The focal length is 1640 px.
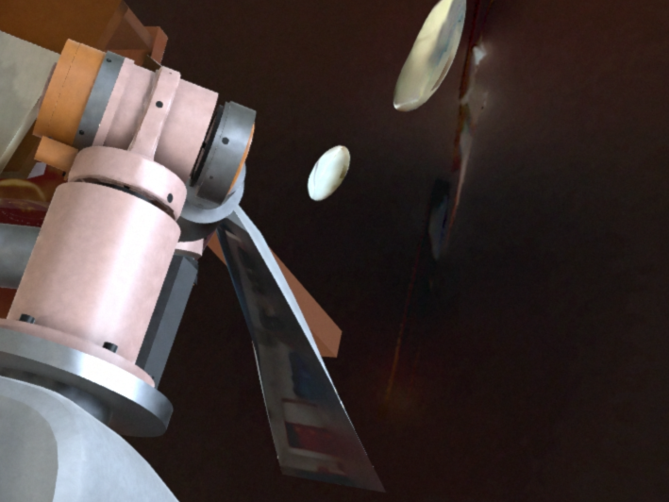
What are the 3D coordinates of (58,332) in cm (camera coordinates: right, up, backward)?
(-18.0, -5.3, -106.4)

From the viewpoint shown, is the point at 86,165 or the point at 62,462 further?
the point at 86,165

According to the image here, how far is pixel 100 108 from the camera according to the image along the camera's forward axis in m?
1.142

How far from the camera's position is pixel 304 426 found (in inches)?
80.07

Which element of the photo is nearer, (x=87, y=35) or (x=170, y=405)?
(x=170, y=405)

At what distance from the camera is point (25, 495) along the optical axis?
970mm

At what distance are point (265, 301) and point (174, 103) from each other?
28.72 inches

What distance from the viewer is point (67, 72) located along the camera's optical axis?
1.142m

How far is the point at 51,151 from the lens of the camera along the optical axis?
3.795 feet

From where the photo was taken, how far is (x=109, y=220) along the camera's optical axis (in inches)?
43.75

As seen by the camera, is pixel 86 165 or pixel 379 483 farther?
pixel 379 483

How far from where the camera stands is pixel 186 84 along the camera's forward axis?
3.850 feet

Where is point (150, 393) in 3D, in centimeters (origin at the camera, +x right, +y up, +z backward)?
(-12.1, -9.4, -107.5)

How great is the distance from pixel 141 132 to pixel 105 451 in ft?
0.813

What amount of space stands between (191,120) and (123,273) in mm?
124

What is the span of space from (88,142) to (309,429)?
93.8 cm

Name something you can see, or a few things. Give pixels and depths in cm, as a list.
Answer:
- dark grey tapered panel (312, 439): 204.4 cm

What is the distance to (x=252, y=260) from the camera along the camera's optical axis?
1811 mm
